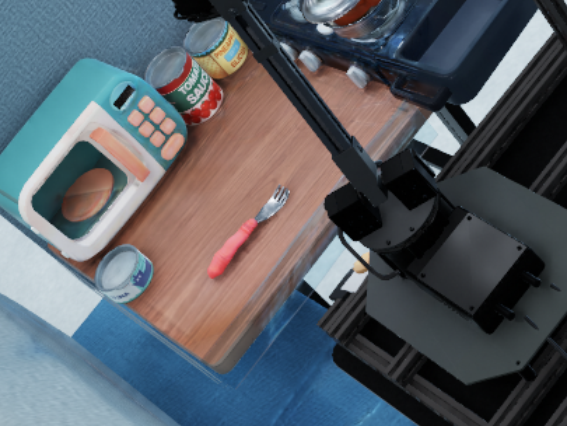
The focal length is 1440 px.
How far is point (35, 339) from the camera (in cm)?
170.0
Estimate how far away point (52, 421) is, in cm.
153.4
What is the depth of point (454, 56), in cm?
168.8
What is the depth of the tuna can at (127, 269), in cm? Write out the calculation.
Physical size ≈ 6.4 cm
Edge pixels: (106, 294), (142, 253)
Size in pixels = √((142 - 106)² + (294 - 253)²) = 55 px
Distance = focal length · physical size / size in pixels = 1440 · 6.4 / 55 = 167.6 cm
